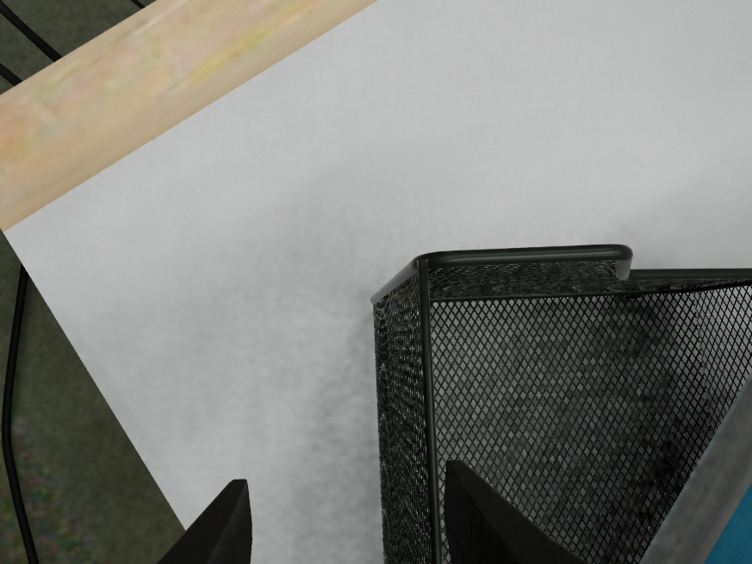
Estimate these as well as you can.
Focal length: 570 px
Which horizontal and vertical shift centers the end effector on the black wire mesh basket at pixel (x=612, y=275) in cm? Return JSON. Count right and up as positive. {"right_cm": 9.7, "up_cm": 0.6}
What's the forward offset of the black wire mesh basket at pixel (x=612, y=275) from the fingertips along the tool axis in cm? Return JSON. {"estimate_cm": 9.6}
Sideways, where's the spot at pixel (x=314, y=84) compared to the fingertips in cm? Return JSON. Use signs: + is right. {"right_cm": -1.1}
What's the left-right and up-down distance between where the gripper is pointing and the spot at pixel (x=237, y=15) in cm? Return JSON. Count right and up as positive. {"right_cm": -5.8, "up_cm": 9.8}
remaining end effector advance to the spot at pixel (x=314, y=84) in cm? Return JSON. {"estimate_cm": 23.8}
